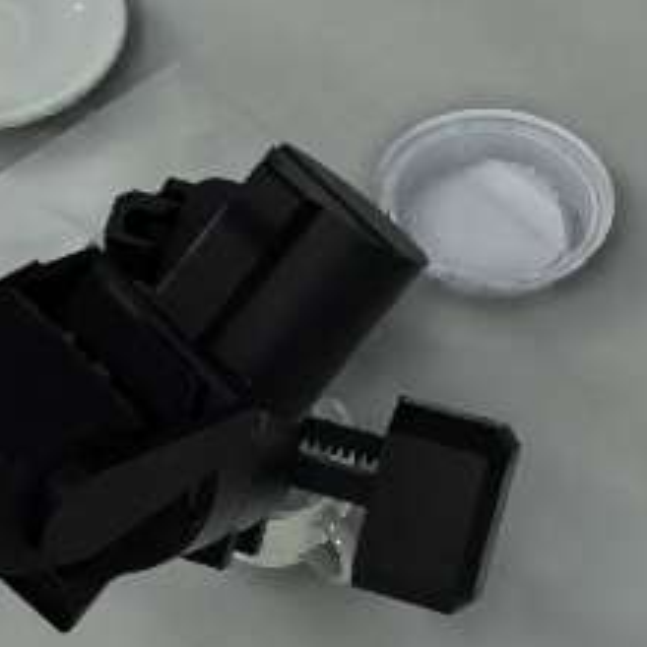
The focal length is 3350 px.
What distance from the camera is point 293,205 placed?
3.067 feet

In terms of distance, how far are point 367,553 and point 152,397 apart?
14.6cm

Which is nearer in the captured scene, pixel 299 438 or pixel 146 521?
pixel 146 521

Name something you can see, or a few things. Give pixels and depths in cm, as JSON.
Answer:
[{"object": "white side plate", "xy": [42, 13], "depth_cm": 135.5}, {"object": "white plastic lid", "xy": [488, 223], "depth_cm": 129.6}]

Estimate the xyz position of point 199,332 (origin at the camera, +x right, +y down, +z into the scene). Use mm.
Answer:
(-35, 3, 944)

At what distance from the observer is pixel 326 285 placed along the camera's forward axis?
3.111ft

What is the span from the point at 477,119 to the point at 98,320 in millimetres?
392

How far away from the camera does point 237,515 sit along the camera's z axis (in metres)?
1.011

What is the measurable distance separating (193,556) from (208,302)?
11.2 centimetres

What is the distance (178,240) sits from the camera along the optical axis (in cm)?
105.0

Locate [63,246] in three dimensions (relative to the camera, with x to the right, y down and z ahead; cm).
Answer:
(-9.9, -2.9, 127.8)

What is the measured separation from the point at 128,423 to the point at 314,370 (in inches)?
2.93

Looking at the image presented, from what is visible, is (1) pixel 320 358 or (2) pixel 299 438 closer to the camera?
(1) pixel 320 358

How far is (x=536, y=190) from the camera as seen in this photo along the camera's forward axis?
1.297 metres

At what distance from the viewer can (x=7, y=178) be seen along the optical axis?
4.283ft

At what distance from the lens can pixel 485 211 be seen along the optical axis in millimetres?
1300

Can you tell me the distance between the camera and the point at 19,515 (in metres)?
0.900
